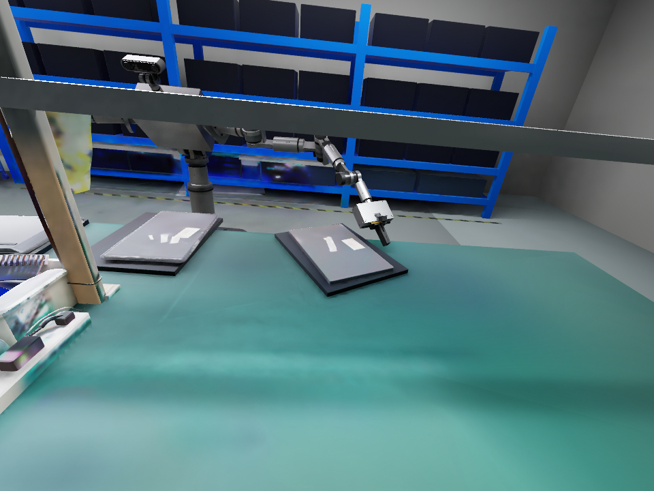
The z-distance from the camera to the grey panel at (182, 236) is 100cm.
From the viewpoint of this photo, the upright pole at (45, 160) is 57cm away.
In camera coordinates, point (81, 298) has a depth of 72cm.
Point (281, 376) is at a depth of 58cm.
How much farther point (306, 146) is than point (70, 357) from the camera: 75cm.
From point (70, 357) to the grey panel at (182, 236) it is 48cm.
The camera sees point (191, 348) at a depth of 63cm.
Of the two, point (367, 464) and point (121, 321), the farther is point (121, 321).
